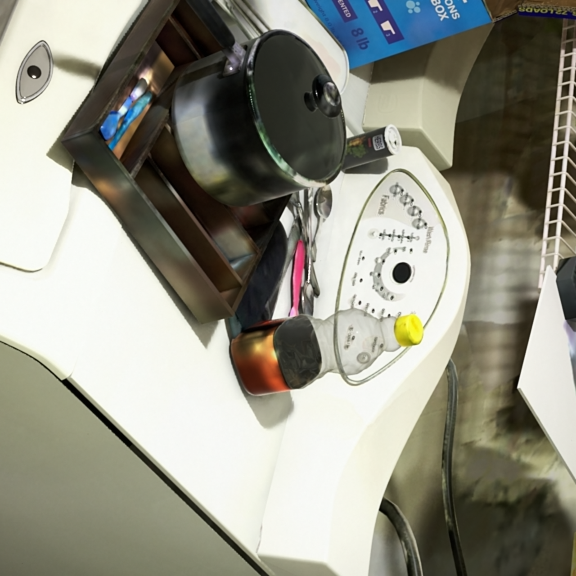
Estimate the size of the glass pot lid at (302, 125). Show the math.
Actual size ≈ 19.0 cm
Opposite edges: (271, 30), (323, 186)
Size in pixels = sqrt((323 - 271)^2 + (186 - 30)^2) = 164 px
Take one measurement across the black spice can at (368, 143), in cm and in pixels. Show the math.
Actual size ≈ 4.0 cm
Opposite edges: (365, 132), (373, 161)
Size in pixels = sqrt((373 - 365)^2 + (161 - 132)^2) = 30 px
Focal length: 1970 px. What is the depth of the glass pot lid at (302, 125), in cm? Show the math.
Distance from the camera = focal length * actual size / size in pixels = 1970 * 19.0 / 164 = 228.2 cm
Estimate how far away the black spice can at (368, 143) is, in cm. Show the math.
Distance from the camera = focal length * actual size / size in pixels = 1970 * 4.0 / 30 = 262.7 cm
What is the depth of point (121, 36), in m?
2.375
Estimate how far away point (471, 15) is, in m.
2.651
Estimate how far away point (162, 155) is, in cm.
231.9
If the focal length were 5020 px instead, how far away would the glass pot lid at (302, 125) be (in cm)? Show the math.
Distance from the camera = focal length * actual size / size in pixels = 5020 * 19.0 / 164 = 581.6 cm
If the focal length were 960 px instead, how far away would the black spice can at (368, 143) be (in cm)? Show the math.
Distance from the camera = focal length * actual size / size in pixels = 960 * 4.0 / 30 = 128.0 cm
